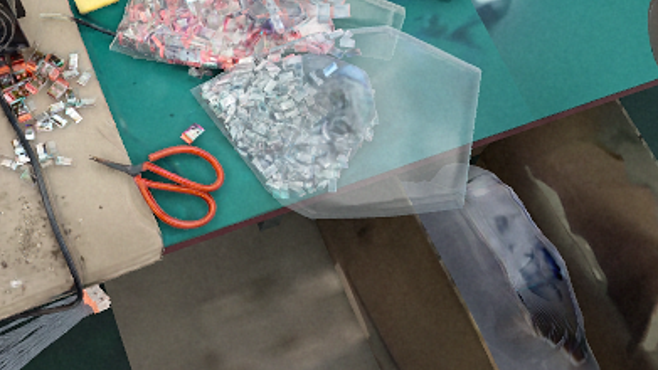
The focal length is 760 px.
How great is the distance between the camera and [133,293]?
54.77 inches

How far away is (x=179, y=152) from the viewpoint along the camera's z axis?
702mm

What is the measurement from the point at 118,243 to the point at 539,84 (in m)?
0.46

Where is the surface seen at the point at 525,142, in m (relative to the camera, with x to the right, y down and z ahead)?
(0.373, -0.081, 1.462)

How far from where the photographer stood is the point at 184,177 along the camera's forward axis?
0.70 meters

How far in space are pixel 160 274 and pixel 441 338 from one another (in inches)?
22.08

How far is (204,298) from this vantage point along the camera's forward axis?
4.633 feet

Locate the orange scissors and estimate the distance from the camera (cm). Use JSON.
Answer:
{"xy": [184, 189], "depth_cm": 68.9}

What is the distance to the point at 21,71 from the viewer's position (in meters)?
0.70

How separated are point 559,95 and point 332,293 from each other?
754 millimetres

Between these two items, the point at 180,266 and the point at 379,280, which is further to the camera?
the point at 180,266

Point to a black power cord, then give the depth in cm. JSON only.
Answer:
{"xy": [39, 179], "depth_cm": 66.0}

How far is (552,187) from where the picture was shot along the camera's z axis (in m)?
1.43

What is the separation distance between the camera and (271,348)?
1402mm

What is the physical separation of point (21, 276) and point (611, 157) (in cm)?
95.7

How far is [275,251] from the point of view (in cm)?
146.9

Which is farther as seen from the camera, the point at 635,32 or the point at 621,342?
the point at 621,342

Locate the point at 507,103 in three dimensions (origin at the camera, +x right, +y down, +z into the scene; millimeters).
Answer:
(184, -84, 797)

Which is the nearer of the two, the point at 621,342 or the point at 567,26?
the point at 567,26
